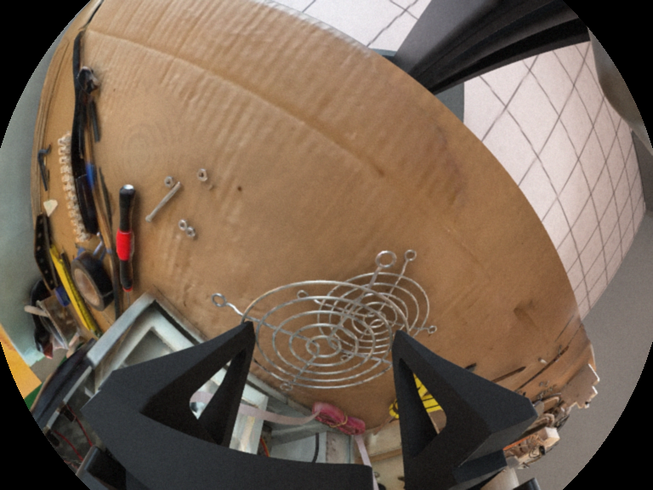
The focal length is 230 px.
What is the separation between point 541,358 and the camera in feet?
0.597

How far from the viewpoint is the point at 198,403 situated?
0.141 m

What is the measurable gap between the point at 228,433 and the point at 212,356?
4.3cm

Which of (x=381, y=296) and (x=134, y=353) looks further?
(x=134, y=353)

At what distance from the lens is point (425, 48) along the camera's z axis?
0.842 feet

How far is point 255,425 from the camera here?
0.527 ft

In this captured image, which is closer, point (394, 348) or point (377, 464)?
point (394, 348)

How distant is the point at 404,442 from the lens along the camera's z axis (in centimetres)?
7.2

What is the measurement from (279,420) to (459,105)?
0.866m

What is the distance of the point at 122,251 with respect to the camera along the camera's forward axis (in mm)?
133

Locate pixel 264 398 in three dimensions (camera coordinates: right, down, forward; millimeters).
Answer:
(-60, 150, 190)

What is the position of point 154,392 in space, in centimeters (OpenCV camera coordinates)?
(-4.2, 3.6, 3.8)

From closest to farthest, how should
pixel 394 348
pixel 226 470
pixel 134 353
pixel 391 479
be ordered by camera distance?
pixel 226 470 → pixel 394 348 → pixel 134 353 → pixel 391 479

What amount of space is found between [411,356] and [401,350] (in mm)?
12

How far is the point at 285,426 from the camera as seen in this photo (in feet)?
0.810

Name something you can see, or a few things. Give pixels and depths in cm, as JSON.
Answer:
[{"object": "black cable", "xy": [88, 158], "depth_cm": 11.1}, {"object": "tape roll", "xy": [93, 269], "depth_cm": 14.5}, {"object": "wire fan guard", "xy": [334, 330], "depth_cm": 10.4}, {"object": "terminal strip", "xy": [72, 205], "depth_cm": 11.8}]

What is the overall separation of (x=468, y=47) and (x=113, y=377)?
15.18 inches

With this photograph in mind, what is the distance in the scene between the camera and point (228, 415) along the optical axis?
7.5 cm
